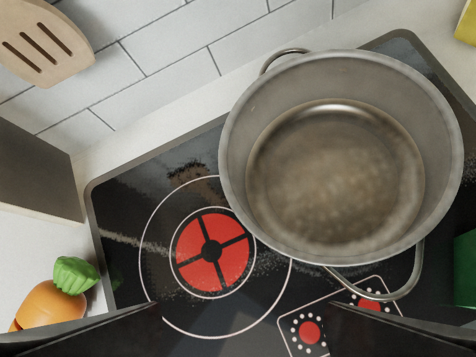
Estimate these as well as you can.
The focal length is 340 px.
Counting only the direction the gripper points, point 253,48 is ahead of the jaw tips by 0.198 meters.
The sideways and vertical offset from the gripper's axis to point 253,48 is 0.010 meters right and 0.062 meters up.
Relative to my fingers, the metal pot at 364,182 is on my right.
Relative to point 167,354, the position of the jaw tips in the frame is higher.
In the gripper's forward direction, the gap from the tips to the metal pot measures 0.111 meters.
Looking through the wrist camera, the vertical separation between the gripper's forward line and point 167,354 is 0.104 meters down.
